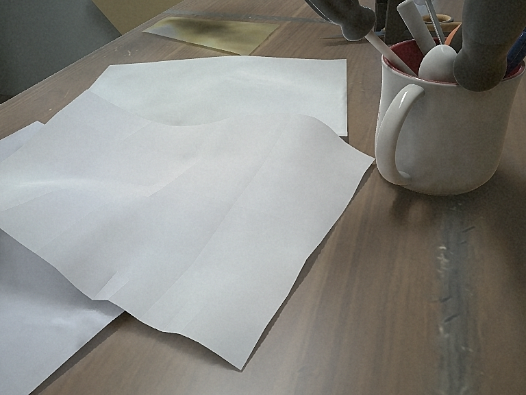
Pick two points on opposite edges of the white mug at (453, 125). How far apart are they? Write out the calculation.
Physical size ≈ 8.9 cm
Edge pixels: (376, 123), (507, 128)
Apparent size = √((507 − 376)² + (128 − 123)²) = 131 px
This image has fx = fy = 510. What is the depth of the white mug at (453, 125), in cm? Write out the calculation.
Distance = focal length × physical size ÷ apparent size = 510 × 8.9 ÷ 131 = 34.6 cm
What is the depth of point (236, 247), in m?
0.322
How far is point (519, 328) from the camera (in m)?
0.270
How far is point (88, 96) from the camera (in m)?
0.486
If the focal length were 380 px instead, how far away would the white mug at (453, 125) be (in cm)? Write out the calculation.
Distance = focal length × physical size ÷ apparent size = 380 × 8.9 ÷ 131 = 25.8 cm
